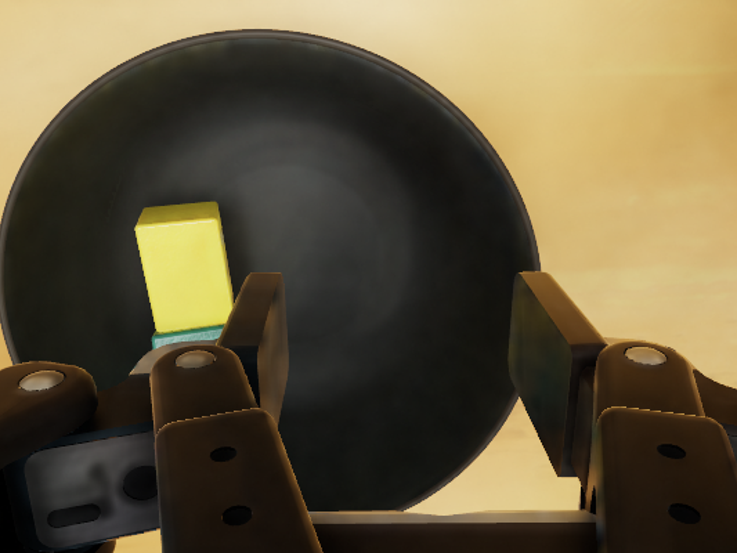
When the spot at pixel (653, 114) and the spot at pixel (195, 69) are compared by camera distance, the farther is the spot at pixel (653, 114).
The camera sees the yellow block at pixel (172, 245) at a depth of 24.2 cm.
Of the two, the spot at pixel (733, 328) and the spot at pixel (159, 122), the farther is the spot at pixel (733, 328).
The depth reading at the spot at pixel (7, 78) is 26.1 cm.
